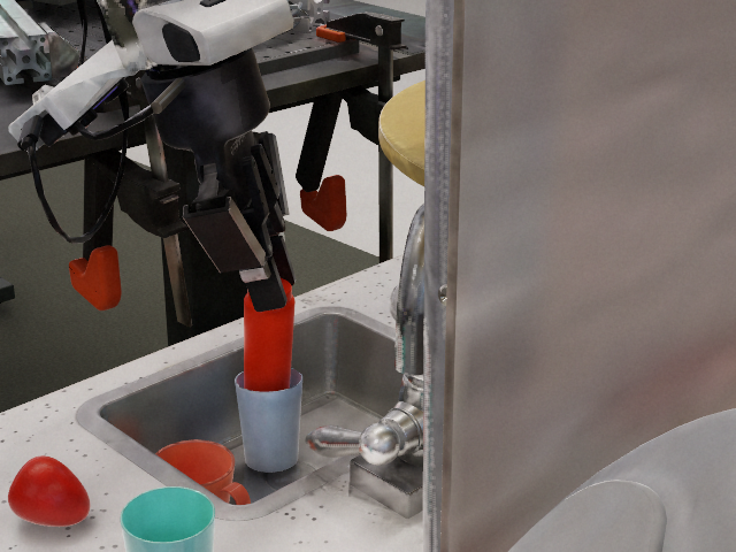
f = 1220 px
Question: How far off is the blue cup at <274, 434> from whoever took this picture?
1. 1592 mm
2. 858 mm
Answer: 2

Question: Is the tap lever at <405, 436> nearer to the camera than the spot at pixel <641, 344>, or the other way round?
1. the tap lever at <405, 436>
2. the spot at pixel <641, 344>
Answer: 2

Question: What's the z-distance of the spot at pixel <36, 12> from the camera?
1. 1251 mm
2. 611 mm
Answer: 1

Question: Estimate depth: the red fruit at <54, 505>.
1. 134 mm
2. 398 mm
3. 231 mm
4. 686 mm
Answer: 4

